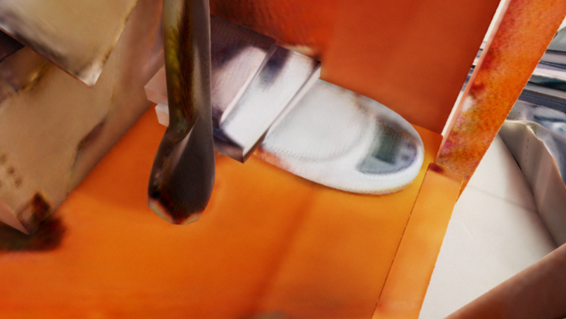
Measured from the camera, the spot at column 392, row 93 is 517 mm away.
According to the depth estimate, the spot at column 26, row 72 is 374 mm from the camera.
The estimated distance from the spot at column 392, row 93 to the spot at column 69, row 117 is 291 mm.
